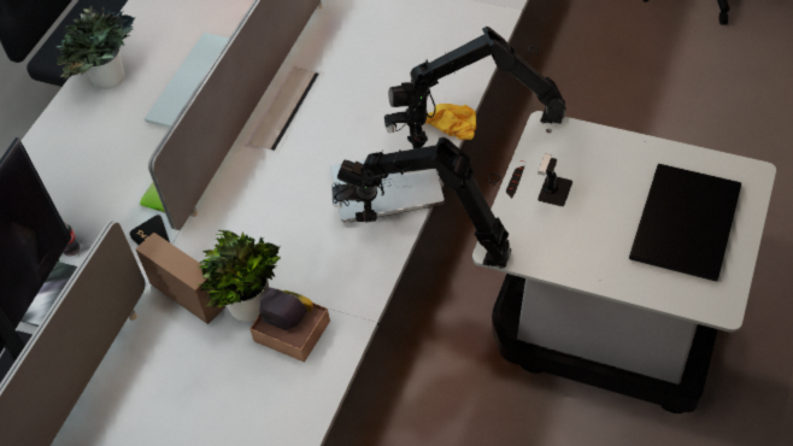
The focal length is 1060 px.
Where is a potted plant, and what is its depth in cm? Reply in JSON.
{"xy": [233, 273], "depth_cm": 285.8}
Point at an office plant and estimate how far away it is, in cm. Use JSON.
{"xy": [100, 57], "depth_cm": 353.8}
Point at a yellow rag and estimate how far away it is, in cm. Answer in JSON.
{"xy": [457, 116], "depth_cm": 343.4}
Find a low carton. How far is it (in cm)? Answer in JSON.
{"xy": [283, 347], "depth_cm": 294.7}
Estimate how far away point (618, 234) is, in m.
3.172
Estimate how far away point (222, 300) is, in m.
2.889
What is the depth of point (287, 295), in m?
2.936
